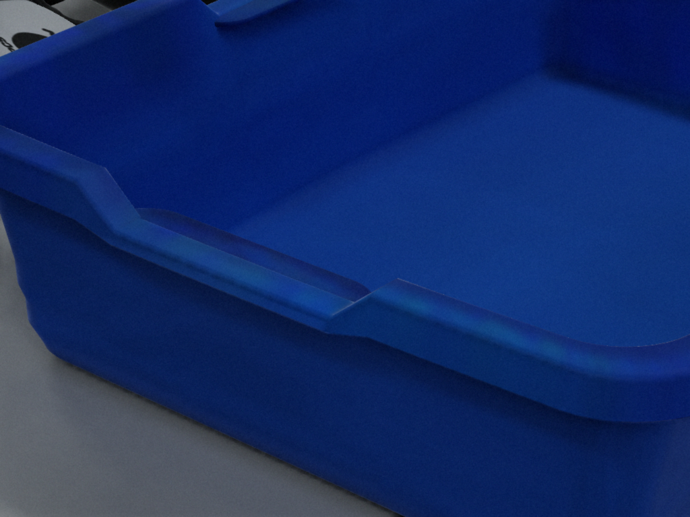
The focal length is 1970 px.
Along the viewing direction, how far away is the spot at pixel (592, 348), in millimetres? 403
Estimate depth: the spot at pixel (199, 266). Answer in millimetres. 457
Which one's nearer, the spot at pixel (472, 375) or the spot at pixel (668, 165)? spot at pixel (472, 375)
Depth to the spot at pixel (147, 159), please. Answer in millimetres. 578
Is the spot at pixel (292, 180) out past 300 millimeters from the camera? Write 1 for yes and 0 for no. 1
